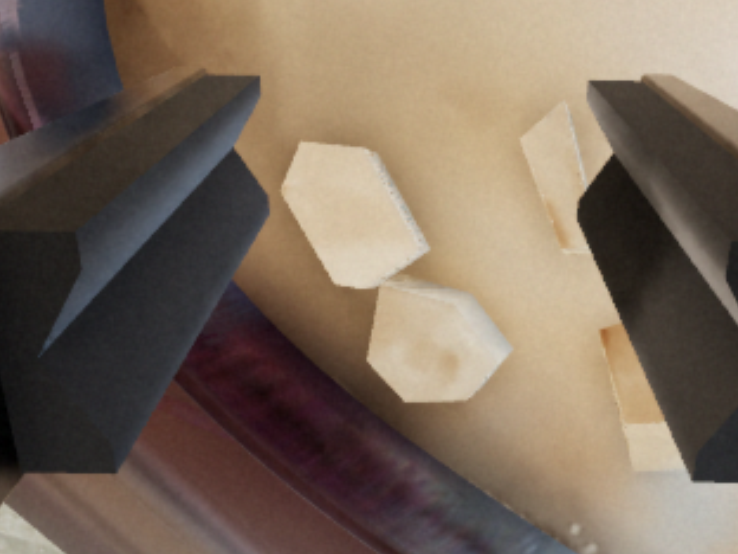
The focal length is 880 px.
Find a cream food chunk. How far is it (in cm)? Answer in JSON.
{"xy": [384, 235], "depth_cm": 21.7}
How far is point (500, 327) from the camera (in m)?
0.237
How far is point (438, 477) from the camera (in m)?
0.246
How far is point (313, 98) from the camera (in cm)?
22.2
